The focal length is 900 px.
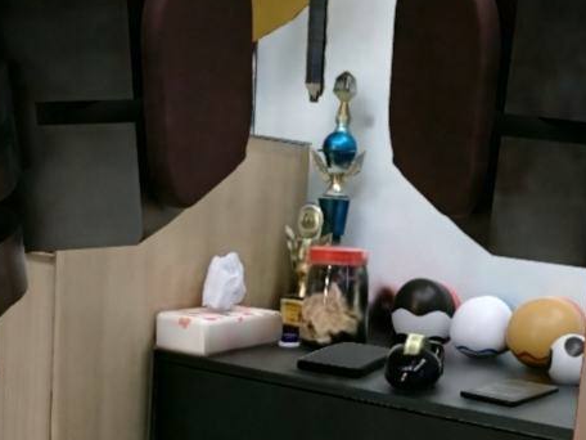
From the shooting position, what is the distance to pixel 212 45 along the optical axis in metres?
0.118

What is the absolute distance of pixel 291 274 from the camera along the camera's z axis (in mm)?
1666

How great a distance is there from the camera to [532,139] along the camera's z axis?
104 millimetres

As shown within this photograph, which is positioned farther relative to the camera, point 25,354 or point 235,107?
point 25,354

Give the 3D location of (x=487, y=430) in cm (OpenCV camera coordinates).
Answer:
(23.7, 25.6, 106.4)

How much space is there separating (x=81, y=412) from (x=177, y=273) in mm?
266

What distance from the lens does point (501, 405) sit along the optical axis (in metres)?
1.104

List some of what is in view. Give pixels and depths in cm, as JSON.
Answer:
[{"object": "clear jar", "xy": [343, 279], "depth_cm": 143.2}, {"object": "tall trophy", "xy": [333, 214], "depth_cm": 163.3}, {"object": "white tissue pack", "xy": [216, 337], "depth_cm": 133.5}, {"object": "black tape dispenser", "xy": [404, 360], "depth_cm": 117.1}]

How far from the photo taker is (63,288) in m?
1.219

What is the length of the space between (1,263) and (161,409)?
1304 mm

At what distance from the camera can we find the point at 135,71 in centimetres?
10.4

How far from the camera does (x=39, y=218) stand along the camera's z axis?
10.7 cm

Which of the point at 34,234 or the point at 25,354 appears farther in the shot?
the point at 25,354

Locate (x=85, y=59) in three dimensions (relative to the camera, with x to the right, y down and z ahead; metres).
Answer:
(-0.022, -0.017, 0.102)

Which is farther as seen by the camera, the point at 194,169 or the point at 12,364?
the point at 12,364

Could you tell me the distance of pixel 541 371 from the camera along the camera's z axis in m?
1.354

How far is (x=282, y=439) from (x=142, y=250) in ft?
1.137

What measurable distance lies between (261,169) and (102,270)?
0.397 meters
